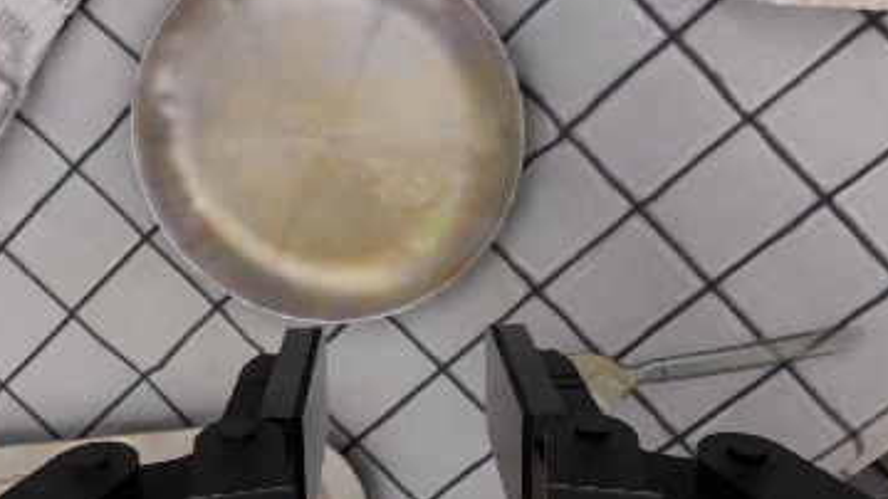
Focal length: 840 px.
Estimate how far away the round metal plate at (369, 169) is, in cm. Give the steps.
Actual size ~ 14.0 cm
Opposite edges: (131, 127), (523, 127)
Apparent size = 523 - 131 = 392 px
Distance from the camera = focal length * actual size / apparent size = 840 * 14.0 / 392 = 30.0 cm
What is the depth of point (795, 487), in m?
0.099
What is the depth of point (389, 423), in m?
0.329
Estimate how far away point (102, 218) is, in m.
0.325
